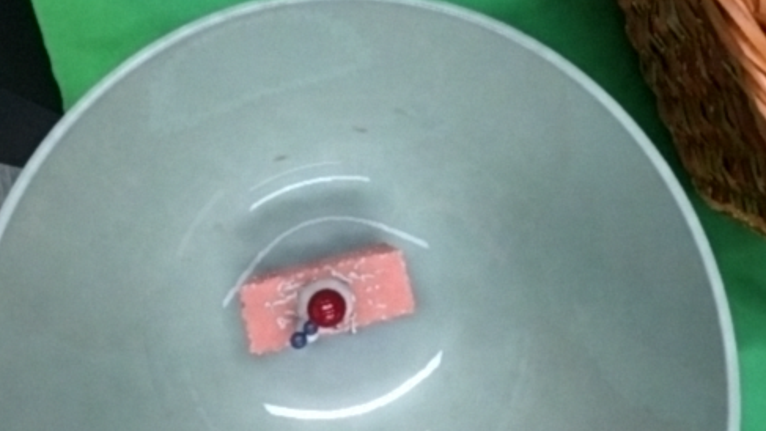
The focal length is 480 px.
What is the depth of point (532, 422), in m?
0.17
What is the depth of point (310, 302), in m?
0.17
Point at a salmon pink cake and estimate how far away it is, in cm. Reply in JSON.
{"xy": [353, 277], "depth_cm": 18.0}
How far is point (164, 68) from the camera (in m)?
0.14
